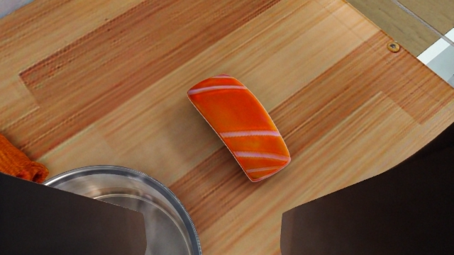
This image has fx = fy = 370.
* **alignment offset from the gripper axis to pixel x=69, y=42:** 10.0 centimeters left; 1.7 centimeters up
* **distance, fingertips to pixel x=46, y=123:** 15.8 centimeters
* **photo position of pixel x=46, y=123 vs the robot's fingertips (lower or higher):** higher
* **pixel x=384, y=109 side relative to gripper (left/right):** right
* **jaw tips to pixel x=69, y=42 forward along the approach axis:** 16.3 centimeters
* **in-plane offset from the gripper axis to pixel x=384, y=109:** 9.7 centimeters right; 1.3 centimeters down
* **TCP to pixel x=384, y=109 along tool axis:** 12.0 centimeters
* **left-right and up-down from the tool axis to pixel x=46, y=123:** 10.3 centimeters left; 2.1 centimeters down
